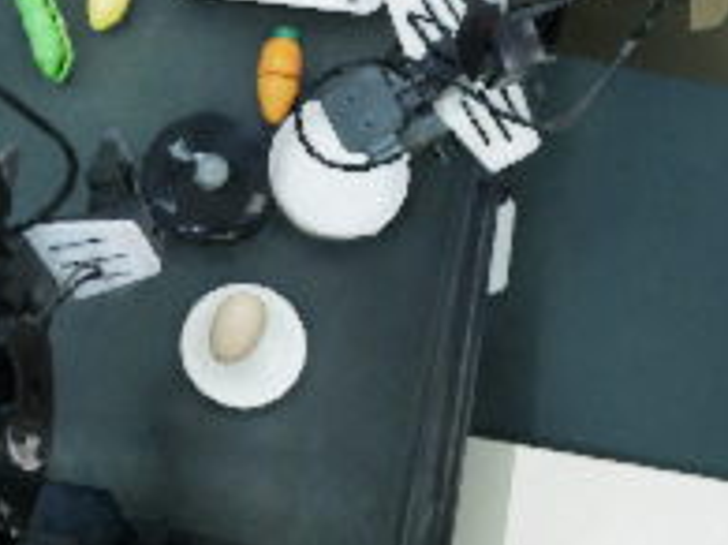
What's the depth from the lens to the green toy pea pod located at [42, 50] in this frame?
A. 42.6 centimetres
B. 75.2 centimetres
B
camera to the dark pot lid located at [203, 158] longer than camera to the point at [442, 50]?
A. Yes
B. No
A
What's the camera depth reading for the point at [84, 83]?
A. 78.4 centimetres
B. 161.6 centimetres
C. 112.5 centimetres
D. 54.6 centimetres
A
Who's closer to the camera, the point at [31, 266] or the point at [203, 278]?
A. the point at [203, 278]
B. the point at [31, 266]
B
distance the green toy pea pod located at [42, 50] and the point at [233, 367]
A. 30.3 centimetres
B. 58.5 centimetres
A
